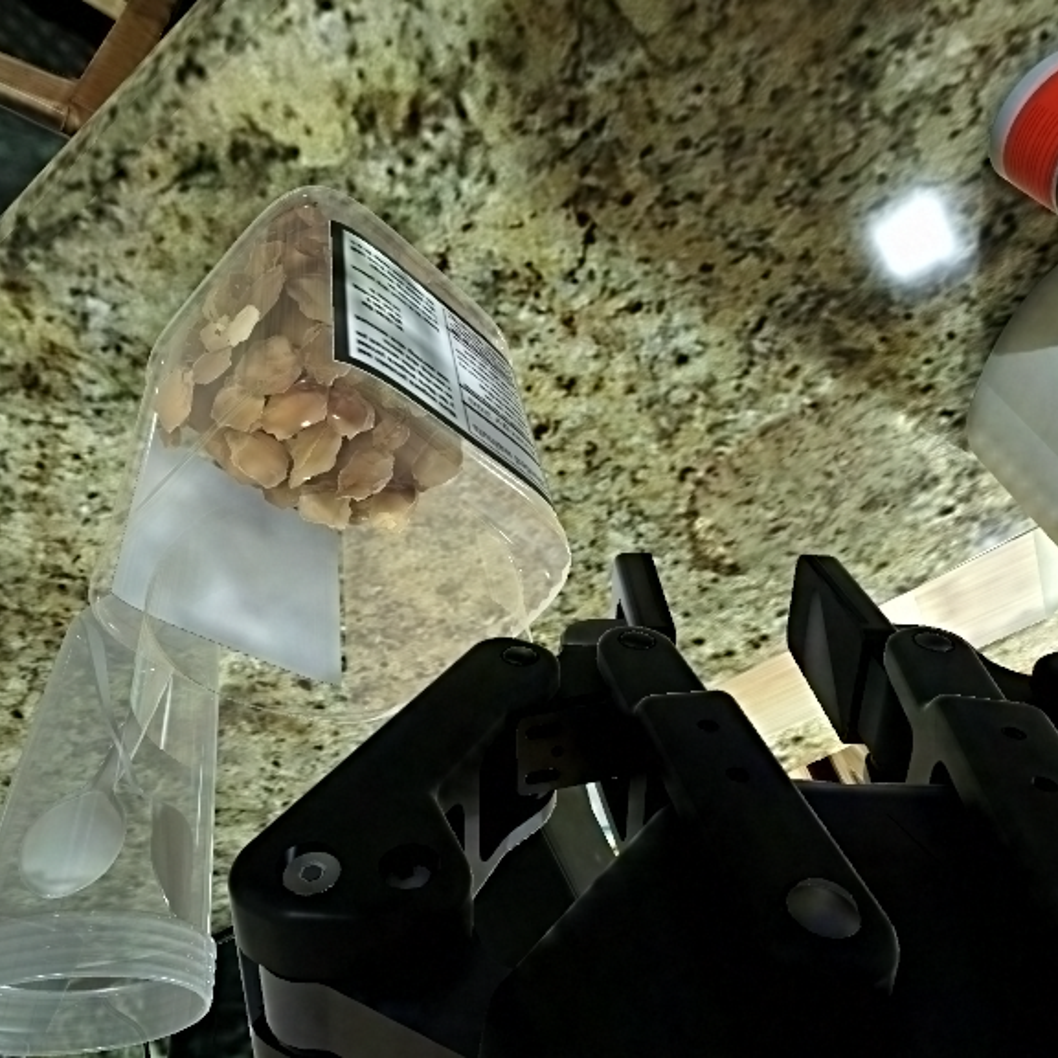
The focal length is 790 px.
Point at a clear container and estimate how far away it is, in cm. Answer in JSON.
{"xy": [261, 504], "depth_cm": 19.1}
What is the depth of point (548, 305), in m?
0.332
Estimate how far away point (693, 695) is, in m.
0.099
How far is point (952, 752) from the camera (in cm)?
9.1
